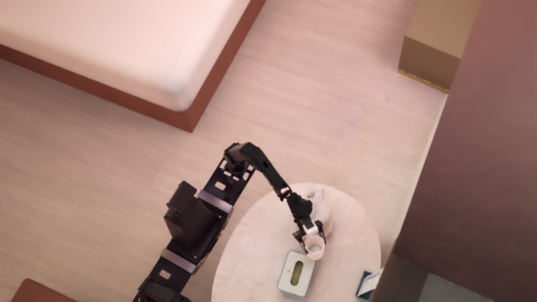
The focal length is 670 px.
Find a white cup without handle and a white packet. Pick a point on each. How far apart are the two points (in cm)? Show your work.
White cup without handle: pixel (314, 246), depth ≈ 259.5 cm
White packet: pixel (373, 282), depth ≈ 254.4 cm
Difference across the image ≈ 25.5 cm
Depth difference = 259.5 - 254.4 = 5.1 cm
Distance = √(difference across the image² + depth difference²) = √(25.5² + 5.1²) = 26.0 cm
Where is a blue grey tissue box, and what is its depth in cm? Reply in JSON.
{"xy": [300, 298], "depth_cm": 258.6}
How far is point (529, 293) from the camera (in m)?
3.030
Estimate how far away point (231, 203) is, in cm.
287.1
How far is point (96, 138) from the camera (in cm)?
387.1
